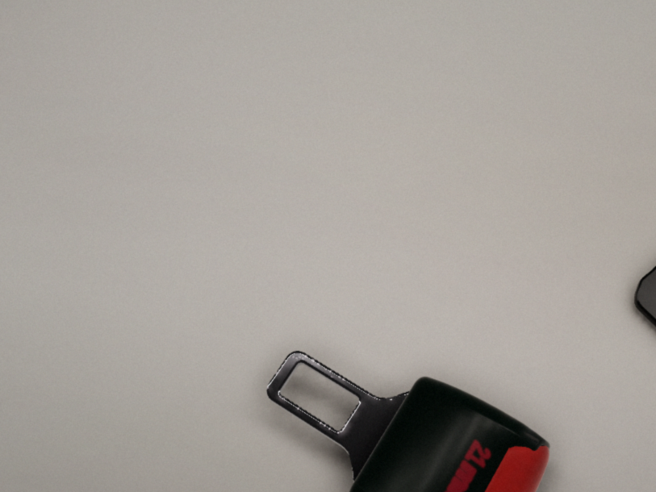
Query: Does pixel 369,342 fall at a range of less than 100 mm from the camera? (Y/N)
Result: N
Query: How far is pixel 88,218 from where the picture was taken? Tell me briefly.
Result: Pixel 88,218 is at a depth of 289 mm.
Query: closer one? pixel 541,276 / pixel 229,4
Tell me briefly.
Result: Looking at pixel 541,276 and pixel 229,4, what sits nearer the lens is pixel 541,276.
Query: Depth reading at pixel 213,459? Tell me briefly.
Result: The depth of pixel 213,459 is 246 mm.
